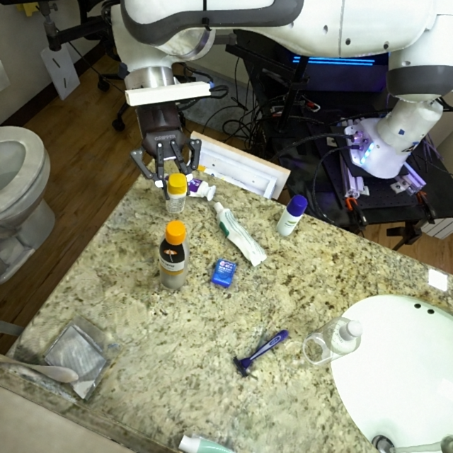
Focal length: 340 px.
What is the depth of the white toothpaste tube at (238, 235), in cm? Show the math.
Actual size ≈ 14.4 cm
Opposite edges: (218, 211), (261, 262)
Apparent size = √((261 − 218)² + (262 − 211)²) = 67 px
Depth = focal length × actual size ÷ apparent size = 340 × 14.4 ÷ 67 = 73.1 cm
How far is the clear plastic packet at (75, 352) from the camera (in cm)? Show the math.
Actual size ≈ 10.6 cm
Opposite edges: (55, 338), (104, 373)
Apparent size = √((104 − 55)² + (373 − 338)²) = 60 px
Depth = focal length × actual size ÷ apparent size = 340 × 10.6 ÷ 60 = 60.1 cm
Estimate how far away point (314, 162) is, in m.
1.08
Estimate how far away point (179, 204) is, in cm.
66.2
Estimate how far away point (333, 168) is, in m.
1.06
